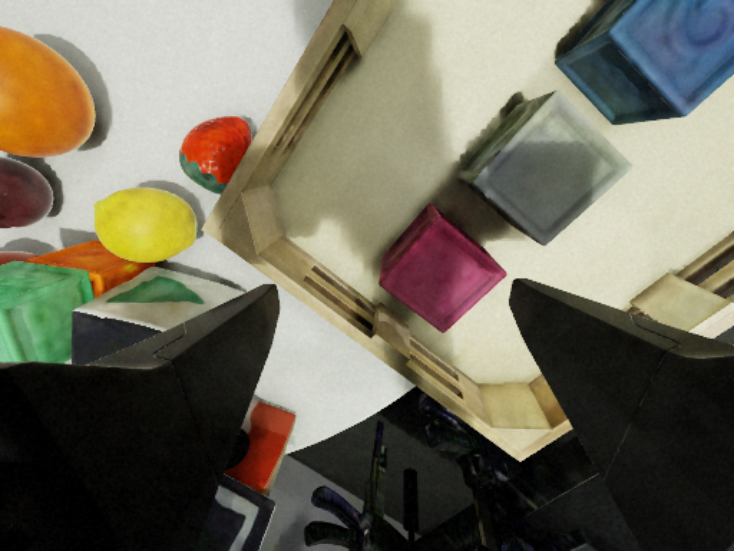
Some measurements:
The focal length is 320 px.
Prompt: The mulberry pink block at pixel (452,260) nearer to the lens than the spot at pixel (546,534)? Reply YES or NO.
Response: YES

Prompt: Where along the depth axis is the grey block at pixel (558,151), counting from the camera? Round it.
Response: Estimated at 16 cm.

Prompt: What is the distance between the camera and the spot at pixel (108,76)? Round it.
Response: Approximately 22 cm.

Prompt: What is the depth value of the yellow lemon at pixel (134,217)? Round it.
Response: Estimated at 20 cm.

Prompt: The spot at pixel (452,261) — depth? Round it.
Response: That's 18 cm.

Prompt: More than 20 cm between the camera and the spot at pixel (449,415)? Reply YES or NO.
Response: YES

